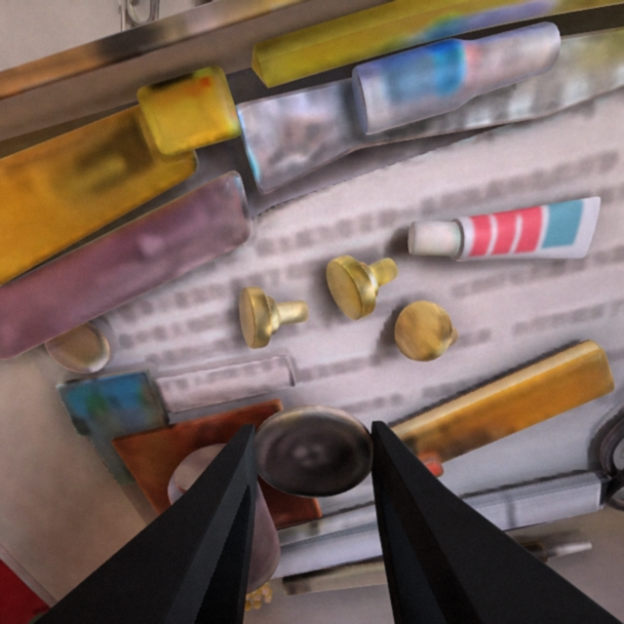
Operator: From the camera's viewpoint, is the orange bar at 545,384 closer in than the flat yellow container at 79,166?
Robot: No.
Operator: Would you say the spot at 28,536 is behind the shiny gold knob at 353,283, depth-wise, from the camera's view?
Robot: Yes.
Operator: Where along the depth axis is the large dark button at 298,458, counting from the camera? (in millimetres) Just the number.
Robot: 105
Operator: What's the distance from my viewpoint to the spot at 276,620? (in millimetres) Just the number.
Robot: 180
Operator: For the log: distance between the shiny gold knob at 353,283 and the large dark button at 298,458? (in millimetres) Just the number.
Robot: 49
Operator: From the camera, how far is the spot at 409,64? (in millimetres) Just the number.
Robot: 76
Operator: Out of the spot at 282,300 and the spot at 25,230, which is closer in?
Robot: spot at 25,230
